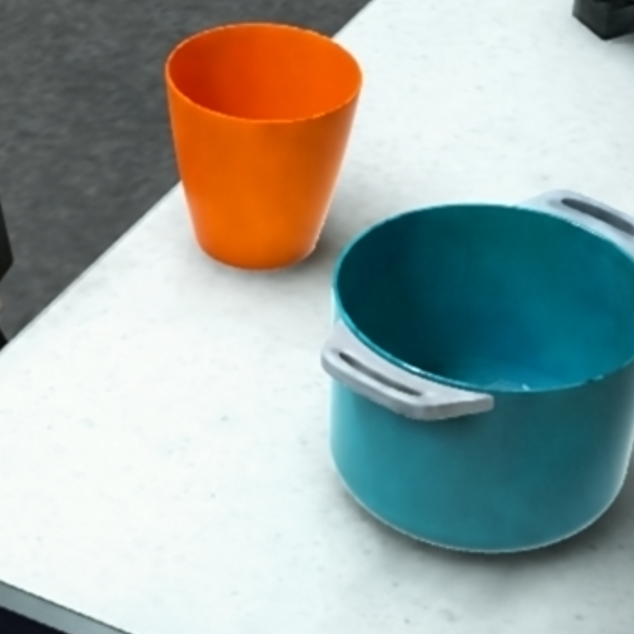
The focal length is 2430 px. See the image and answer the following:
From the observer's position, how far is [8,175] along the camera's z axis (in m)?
2.66

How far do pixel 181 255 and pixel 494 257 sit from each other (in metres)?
0.15

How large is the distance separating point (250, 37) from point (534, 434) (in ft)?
0.85

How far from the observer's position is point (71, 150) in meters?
2.71

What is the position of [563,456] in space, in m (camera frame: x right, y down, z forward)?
(0.083, 0.047, 0.825)

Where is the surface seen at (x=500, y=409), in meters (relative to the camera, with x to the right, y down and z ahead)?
(0.060, 0.030, 0.806)

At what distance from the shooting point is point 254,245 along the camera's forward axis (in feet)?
3.21

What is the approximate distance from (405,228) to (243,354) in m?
0.10

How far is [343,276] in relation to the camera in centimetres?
86.3

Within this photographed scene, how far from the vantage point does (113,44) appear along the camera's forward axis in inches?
114.75

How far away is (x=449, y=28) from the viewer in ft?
3.83

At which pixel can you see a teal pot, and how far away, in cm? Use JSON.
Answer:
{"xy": [480, 438], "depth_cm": 81.4}

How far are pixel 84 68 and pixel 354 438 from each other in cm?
206.5

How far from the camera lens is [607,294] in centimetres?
88.6

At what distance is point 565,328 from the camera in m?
0.91

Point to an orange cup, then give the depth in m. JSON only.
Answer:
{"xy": [286, 84], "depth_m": 1.007}
